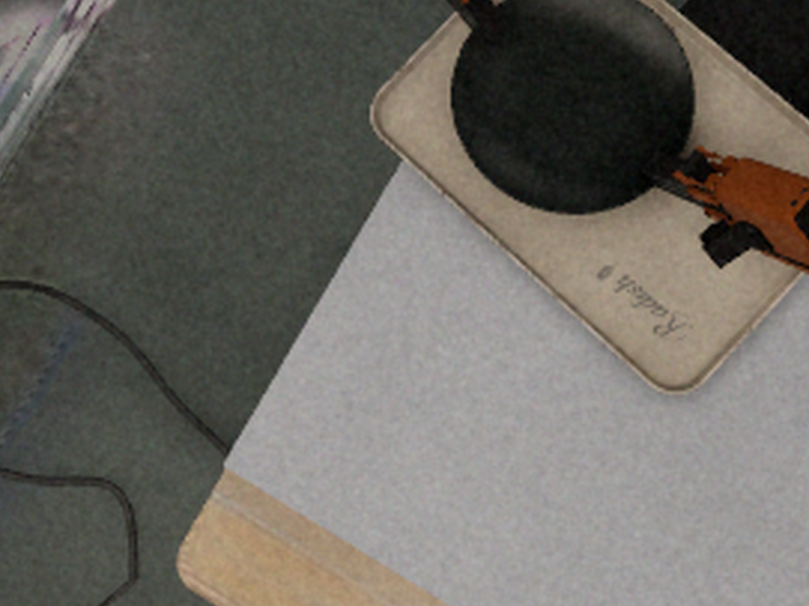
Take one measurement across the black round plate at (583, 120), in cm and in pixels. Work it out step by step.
Real size: about 20.8 cm
Edges: (450, 98), (694, 98)
Size in the image = 694 - 450 = 244 px
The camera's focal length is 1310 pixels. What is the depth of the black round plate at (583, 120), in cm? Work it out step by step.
Depth = focal length * real size / size in the image = 1310 * 20.8 / 244 = 111.7 cm
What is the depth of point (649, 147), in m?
1.115
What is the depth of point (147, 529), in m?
1.717
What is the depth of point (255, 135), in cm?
182.2
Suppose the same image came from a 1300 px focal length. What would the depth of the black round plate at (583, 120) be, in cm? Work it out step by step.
Depth = focal length * real size / size in the image = 1300 * 20.8 / 244 = 110.8 cm
